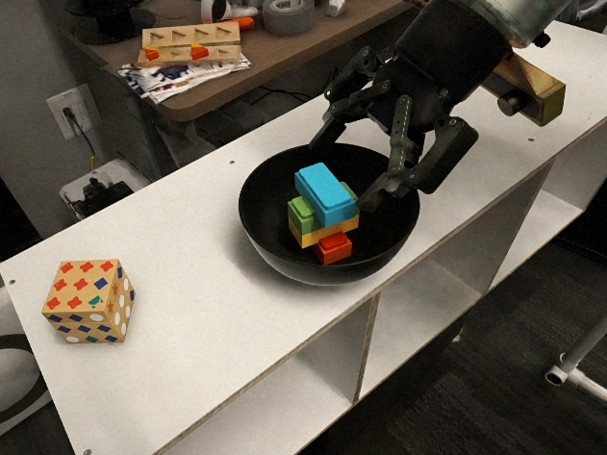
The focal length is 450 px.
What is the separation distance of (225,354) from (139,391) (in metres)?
0.082

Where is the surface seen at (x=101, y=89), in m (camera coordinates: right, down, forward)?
(-0.636, -0.431, 1.330)

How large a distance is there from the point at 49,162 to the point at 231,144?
1.017 m

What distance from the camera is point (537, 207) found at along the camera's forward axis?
93.9cm

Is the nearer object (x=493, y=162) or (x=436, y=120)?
(x=436, y=120)

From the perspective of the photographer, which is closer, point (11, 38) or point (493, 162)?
point (493, 162)

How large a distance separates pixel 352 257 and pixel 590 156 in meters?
0.621

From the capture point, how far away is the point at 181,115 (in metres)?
0.824

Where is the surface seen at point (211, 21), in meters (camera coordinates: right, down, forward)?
(-0.215, -0.470, 1.006)

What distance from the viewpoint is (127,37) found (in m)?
1.026

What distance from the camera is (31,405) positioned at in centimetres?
112.1

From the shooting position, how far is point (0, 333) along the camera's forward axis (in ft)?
2.968

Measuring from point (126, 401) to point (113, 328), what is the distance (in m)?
0.065

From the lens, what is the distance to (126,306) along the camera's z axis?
41.4 cm

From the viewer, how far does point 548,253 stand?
1.560 metres

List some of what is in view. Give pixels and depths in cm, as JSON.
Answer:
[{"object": "puzzle cube", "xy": [108, 293], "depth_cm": 37.4}, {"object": "printed packet", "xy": [156, 85], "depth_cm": 86.6}, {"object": "filament reel", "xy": [128, 20], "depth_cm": 105.6}]

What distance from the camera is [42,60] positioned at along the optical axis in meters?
1.165

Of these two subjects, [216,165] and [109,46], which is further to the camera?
[109,46]
